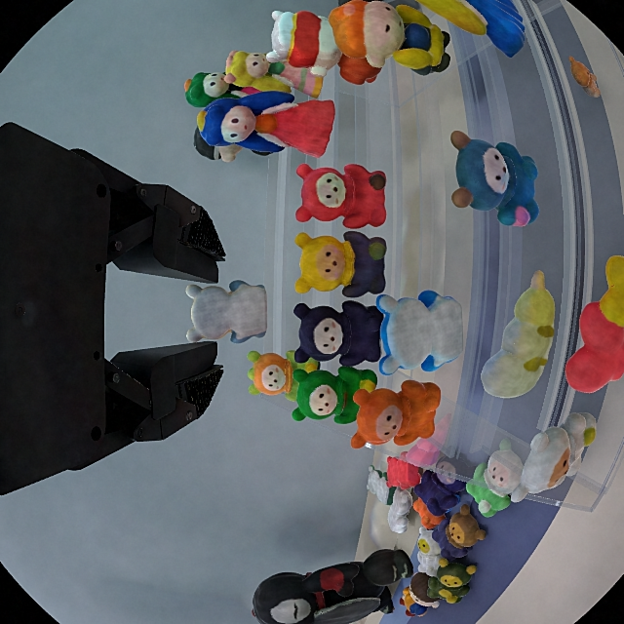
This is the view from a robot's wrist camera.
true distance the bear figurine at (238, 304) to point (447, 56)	8.2 inches
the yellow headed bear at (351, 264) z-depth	6.8 inches
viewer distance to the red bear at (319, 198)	6.6 inches
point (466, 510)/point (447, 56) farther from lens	point (466, 510)
